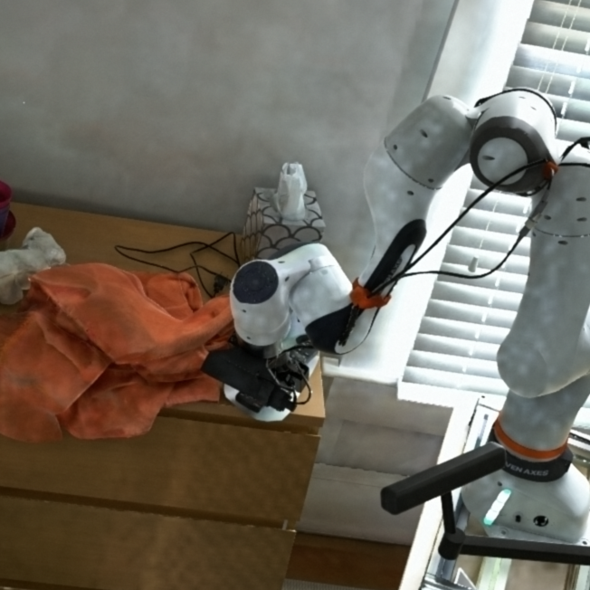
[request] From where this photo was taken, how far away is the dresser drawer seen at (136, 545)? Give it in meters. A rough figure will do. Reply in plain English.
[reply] 2.9m or so.
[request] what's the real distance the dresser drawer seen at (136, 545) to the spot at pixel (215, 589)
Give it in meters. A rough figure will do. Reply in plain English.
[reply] About 0.2m.
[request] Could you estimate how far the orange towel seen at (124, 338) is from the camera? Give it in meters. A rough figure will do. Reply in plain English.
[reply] 2.6m or so.
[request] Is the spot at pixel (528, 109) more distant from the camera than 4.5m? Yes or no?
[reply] no
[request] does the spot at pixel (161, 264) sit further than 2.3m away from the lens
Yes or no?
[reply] yes
